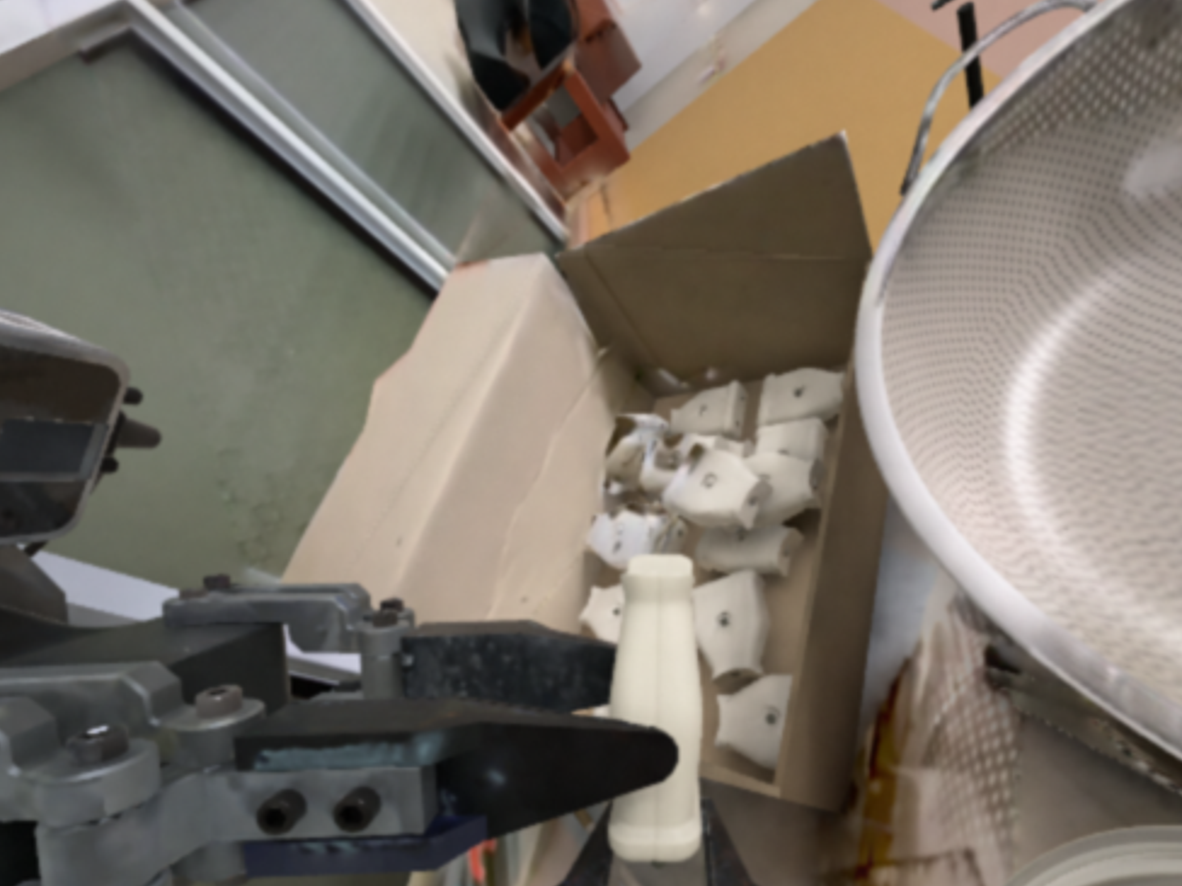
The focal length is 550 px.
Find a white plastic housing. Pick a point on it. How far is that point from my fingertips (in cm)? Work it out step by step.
Where the fingertips would meet: at (661, 802), depth ≈ 12.2 cm
White plastic housing: at (657, 630), depth ≈ 9.1 cm
Ahead = object depth - fingertip depth = 9.1 - 12.2 = -3.1 cm
Right of the fingertips ≈ 0.0 cm
Down from the fingertips ≈ -4.4 cm
Straight-line distance = sqrt(ahead^2 + right^2 + down^2) = sqrt((-3.1)^2 + 0.0^2 + (-4.4)^2) = 5.4 cm
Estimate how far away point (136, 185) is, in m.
0.508
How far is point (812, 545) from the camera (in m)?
0.253
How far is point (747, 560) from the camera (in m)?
0.251
